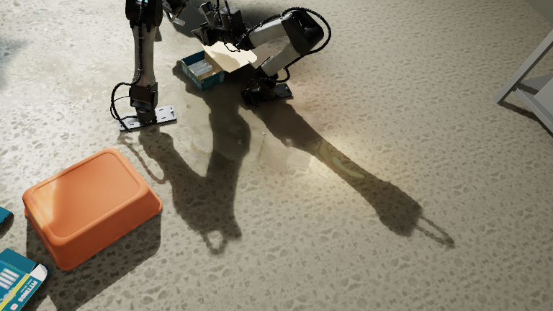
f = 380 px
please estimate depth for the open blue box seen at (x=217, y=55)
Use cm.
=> Looks like 150.2 cm.
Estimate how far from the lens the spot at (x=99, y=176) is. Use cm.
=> 109.7 cm from the camera.
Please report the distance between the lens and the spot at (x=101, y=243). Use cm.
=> The depth is 106.6 cm.
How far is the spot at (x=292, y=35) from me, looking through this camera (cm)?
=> I'd estimate 116.5 cm.
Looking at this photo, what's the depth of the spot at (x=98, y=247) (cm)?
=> Approximately 106.4 cm.
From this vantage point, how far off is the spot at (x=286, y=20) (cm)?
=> The spot at (x=286, y=20) sits about 114.1 cm away.
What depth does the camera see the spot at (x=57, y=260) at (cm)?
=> Roughly 101.9 cm.
